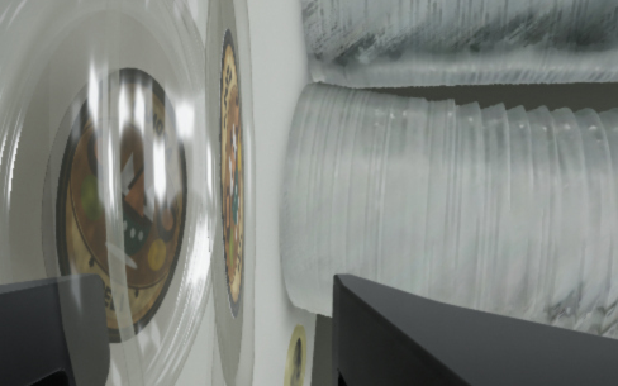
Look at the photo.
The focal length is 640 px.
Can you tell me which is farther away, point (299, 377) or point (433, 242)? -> point (299, 377)
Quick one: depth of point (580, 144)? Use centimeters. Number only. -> 34.8
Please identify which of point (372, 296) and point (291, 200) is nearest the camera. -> point (372, 296)
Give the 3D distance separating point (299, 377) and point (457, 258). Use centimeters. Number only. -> 16.6
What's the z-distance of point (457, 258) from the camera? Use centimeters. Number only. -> 34.5
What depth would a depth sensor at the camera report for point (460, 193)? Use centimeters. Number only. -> 34.6
